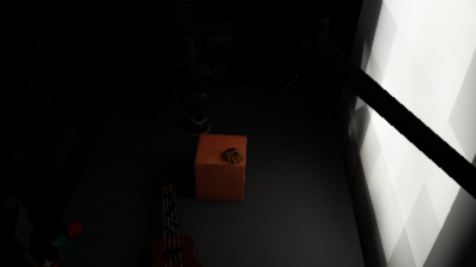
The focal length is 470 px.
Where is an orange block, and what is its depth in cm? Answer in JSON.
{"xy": [208, 165], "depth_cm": 94.4}
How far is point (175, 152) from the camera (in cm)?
112.4
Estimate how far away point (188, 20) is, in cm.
97.8
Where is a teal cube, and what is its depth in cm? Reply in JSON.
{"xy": [62, 248], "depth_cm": 85.3}
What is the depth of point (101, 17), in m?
1.799
